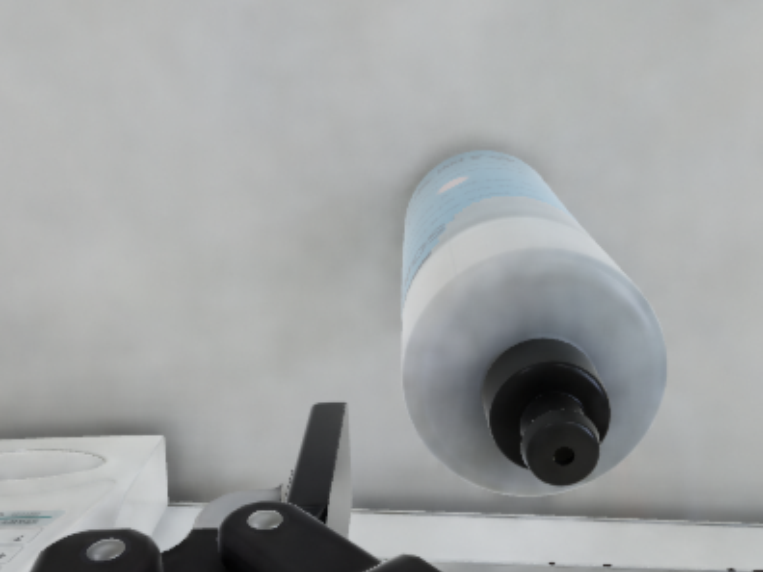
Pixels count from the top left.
How far do you have to raise or lower the gripper, in its own frame, to point straight at pixel x=114, y=490? In meters, please. Return JSON. Use signs: + is down. Answer: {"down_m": 0.092}
Where does pixel x=652, y=95 sit relative to the end effector, in its frame, along all three axes? In meters, please. Return JSON. Count right and down and forward as positive. Answer: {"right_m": 0.066, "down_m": -0.044, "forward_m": 0.206}
For the hand to aim right at pixel x=459, y=253, up or down according to its camera? Return JSON. Answer: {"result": "up"}
Does pixel x=114, y=490 lie on the left-hand or right-hand side of the gripper? Return JSON. Answer: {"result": "left"}
Robot, how far forward along the tool axis is pixel x=114, y=490 from your fingertips? In meters, please. Return JSON. Answer: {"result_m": 0.136}
can u tell if pixel x=459, y=253 is left or right of gripper
Return JSON. Answer: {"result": "left"}
